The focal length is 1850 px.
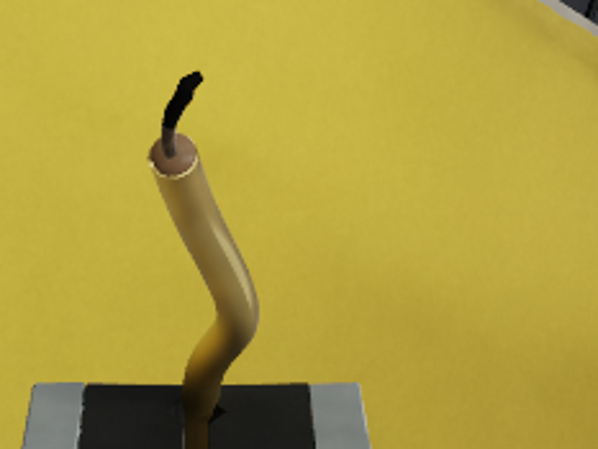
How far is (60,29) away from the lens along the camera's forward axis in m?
0.336

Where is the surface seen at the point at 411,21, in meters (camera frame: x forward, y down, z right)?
(0.398, -0.043, 0.024)

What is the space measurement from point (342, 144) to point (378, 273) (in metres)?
0.029

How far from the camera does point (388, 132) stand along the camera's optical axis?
0.394 m

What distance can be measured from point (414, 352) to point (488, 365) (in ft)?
0.080

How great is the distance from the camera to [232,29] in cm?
36.4

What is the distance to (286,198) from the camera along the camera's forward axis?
0.374 metres

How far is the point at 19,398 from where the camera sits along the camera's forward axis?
0.331m

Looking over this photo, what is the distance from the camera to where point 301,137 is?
37.7 centimetres

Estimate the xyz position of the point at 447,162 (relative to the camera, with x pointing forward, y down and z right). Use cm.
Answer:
(40.7, -1.3, 3.2)

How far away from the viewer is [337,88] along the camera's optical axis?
0.384 metres

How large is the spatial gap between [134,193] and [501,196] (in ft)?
0.341

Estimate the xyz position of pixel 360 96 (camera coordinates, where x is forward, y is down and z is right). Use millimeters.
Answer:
(388, -27, 13)

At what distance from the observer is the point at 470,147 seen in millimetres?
411

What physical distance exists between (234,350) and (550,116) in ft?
0.926

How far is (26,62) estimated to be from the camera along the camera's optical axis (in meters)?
0.331
